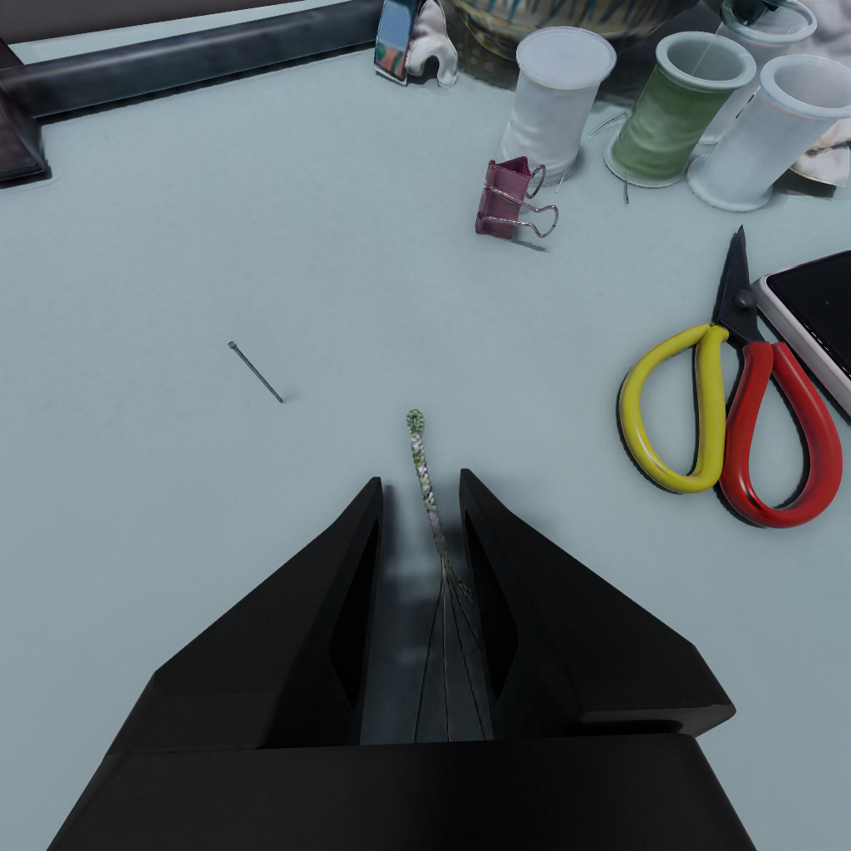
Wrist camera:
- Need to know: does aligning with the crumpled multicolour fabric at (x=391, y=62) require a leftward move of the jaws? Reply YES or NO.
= YES
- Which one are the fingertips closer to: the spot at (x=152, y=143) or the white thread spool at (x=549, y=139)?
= white thread spool at (x=549, y=139)
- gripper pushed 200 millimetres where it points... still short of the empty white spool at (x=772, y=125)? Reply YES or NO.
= NO
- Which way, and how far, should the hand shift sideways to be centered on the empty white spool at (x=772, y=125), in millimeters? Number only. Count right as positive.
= +177
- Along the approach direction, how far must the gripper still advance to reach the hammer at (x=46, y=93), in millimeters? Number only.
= 195
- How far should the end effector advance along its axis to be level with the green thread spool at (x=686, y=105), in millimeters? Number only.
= 129
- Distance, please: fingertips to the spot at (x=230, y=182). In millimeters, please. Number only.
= 220
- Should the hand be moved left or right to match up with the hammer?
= left
